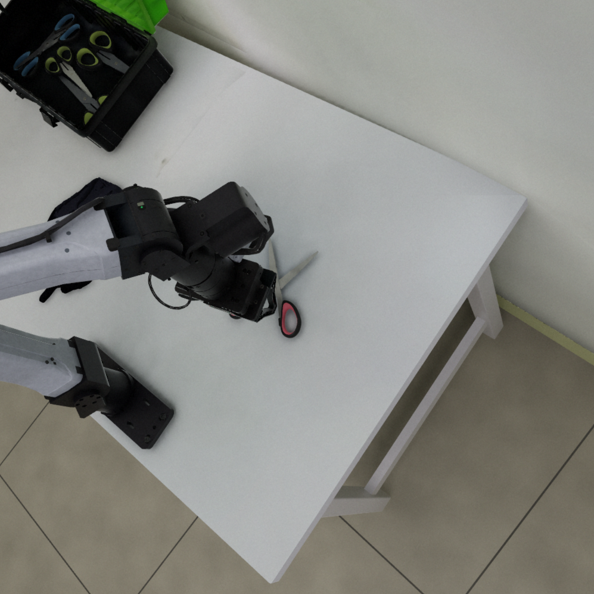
Input: What's the distance from my viewpoint to the green handled scissors at <117, 65>, in centimetres? Roughly is fine.
Output: It's 115 centimeters away.
Input: How far apart, point to point, are the green handled scissors at <117, 65> and the red handled scissors at <284, 305>, in centimetres? Roughly is fine.
Output: About 59 centimeters.
Input: What's the distance from my viewpoint to the red handled scissors at <284, 305>, in centimetres? Roughly is fine.
Output: Close to 89 centimeters.
